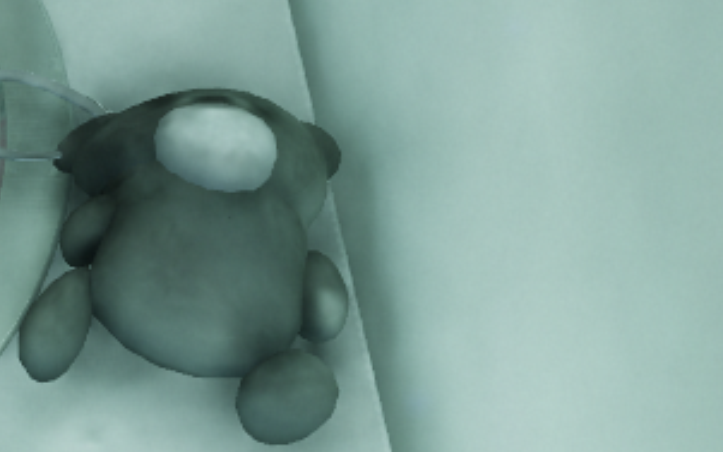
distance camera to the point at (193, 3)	59 centimeters
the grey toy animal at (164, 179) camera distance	53 centimeters
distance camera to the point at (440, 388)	53 centimeters
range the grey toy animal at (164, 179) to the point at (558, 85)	10 centimeters
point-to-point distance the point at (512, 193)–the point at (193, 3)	13 centimeters
